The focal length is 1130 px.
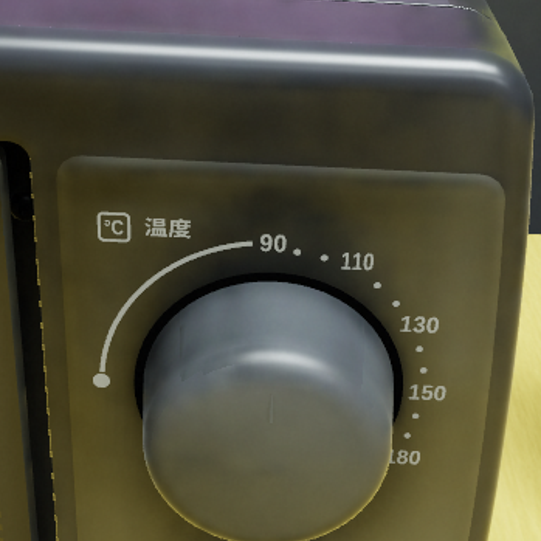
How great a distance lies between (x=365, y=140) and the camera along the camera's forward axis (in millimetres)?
146

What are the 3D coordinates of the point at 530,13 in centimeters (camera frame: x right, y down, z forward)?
(14.8, -14.6, 65.5)

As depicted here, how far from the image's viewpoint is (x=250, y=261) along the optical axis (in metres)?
0.155

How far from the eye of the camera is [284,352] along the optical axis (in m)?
0.144

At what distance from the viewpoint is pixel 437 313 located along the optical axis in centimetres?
15.8

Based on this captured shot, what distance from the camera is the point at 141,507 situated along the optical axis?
0.176m

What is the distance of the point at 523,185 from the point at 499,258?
0.42 inches

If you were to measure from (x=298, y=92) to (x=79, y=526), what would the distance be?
0.261ft

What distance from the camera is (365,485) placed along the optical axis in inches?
5.95

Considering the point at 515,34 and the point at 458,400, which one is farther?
the point at 515,34

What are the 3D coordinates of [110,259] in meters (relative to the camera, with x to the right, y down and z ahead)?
(-0.022, -0.001, 0.155)

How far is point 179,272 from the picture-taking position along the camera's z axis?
0.156 m

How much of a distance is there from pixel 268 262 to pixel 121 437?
37 millimetres

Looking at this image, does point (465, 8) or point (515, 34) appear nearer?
point (465, 8)

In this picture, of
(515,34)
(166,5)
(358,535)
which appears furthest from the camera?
(515,34)

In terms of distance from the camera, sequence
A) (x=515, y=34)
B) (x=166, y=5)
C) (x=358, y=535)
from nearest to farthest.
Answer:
1. (x=166, y=5)
2. (x=358, y=535)
3. (x=515, y=34)

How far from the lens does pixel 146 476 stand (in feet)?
0.568

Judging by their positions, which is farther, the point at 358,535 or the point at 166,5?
the point at 358,535

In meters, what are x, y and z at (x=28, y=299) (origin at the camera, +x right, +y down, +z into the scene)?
(-0.036, 0.004, 0.168)

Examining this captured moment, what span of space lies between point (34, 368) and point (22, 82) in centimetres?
4.9

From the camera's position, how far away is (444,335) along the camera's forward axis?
160 mm
